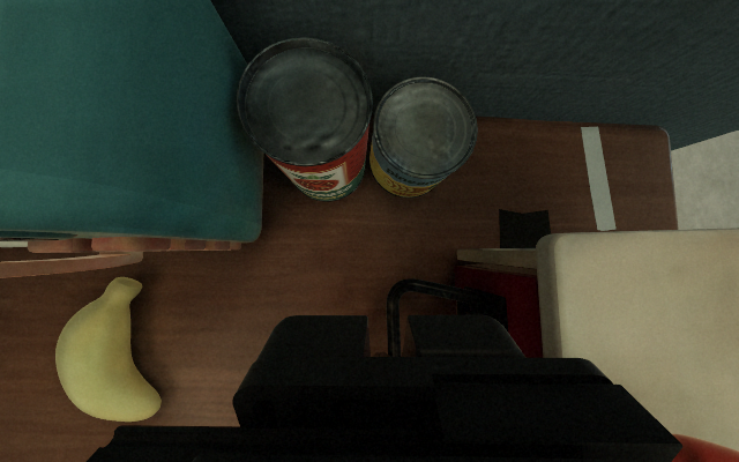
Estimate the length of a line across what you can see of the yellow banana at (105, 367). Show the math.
Actual span ~ 7.8 cm
Edge pixels: (94, 300), (115, 420)
Apparent span = sqrt((115 - 94)**2 + (420 - 300)**2) = 122 px
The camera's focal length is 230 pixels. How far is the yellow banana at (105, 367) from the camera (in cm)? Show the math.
Distance = focal length * actual span / apparent span = 230 * 7.8 / 122 = 14.7 cm
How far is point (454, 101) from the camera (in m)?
0.141
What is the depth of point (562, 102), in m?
0.179
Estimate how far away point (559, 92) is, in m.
0.169
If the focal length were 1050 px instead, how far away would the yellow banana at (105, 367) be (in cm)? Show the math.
Distance = focal length * actual span / apparent span = 1050 * 7.8 / 122 = 67.1 cm
